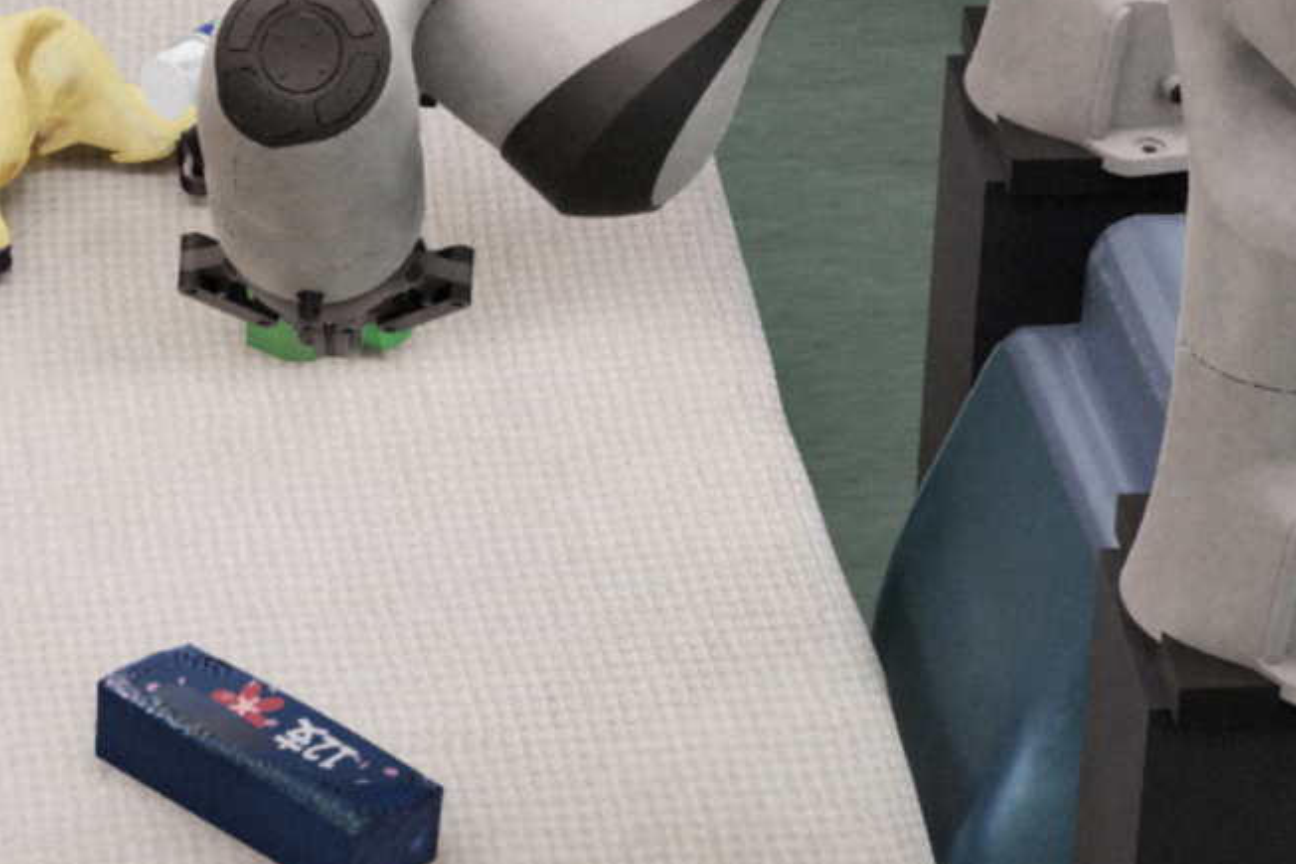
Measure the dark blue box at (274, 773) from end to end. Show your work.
Real size ≈ 17.2 cm
Edge pixels: (107, 674), (426, 863)
Apparent size = sqrt((426 - 107)^2 + (863 - 674)^2) = 371 px
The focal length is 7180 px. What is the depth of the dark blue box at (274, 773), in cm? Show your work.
Distance = focal length * real size / apparent size = 7180 * 17.2 / 371 = 332.9 cm
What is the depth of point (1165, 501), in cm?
326.9
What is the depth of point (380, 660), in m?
3.267
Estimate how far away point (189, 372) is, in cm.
348.9
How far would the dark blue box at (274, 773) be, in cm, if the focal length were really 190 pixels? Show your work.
Distance = focal length * real size / apparent size = 190 * 17.2 / 371 = 8.8 cm
